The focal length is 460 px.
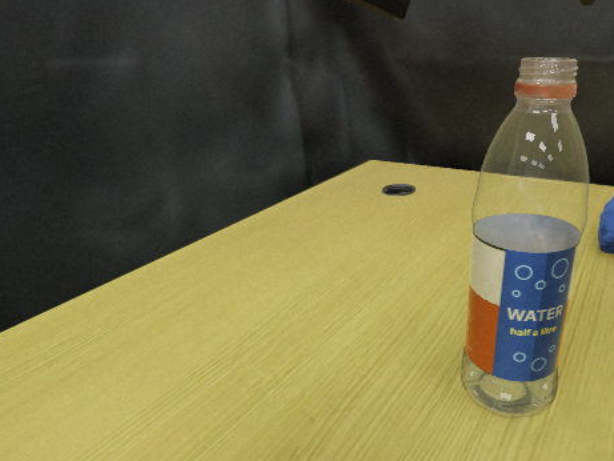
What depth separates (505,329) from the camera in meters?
0.257

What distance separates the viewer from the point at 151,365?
39.5 cm

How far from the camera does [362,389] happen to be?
1.086 feet

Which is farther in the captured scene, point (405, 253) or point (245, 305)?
point (405, 253)

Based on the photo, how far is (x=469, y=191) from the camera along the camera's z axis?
0.690 m

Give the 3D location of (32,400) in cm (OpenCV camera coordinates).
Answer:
(-19.9, 12.6, 37.7)

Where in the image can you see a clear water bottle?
(528, 159)

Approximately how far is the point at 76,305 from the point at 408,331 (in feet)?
1.106

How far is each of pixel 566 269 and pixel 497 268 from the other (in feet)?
0.126

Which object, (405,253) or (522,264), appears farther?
(405,253)

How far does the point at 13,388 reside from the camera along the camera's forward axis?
0.394 m

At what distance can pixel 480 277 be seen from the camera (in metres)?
0.261

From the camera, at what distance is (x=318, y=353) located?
37.6 cm

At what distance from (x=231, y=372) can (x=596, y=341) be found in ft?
0.953

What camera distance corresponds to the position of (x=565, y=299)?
0.813 ft

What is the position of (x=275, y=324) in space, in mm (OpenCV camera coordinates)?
(-26, 85, 424)

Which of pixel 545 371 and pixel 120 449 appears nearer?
pixel 545 371

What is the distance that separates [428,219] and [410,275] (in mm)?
157
